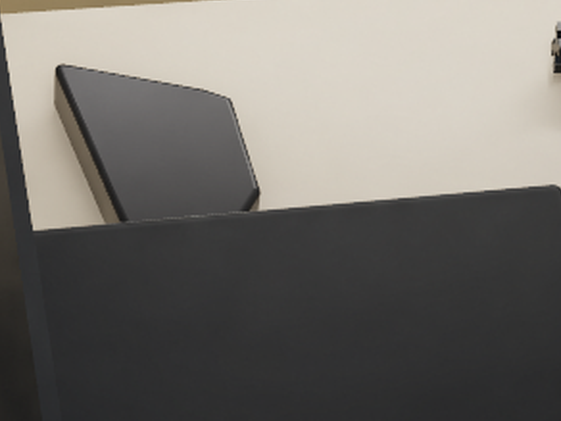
Say which is nearer to the lens: the surface at x=404, y=316 or the surface at x=506, y=20.
surface at x=404, y=316
What is the depth value of the surface at x=114, y=43 (mm)? Leave out the unit.
1273
Which is farther from the spot the photo was taken from, the surface at x=327, y=239 or the surface at x=306, y=72?
surface at x=306, y=72
So how far away from us is the surface at x=45, y=202 in this picture (mm)? Leave out the unit.
1199
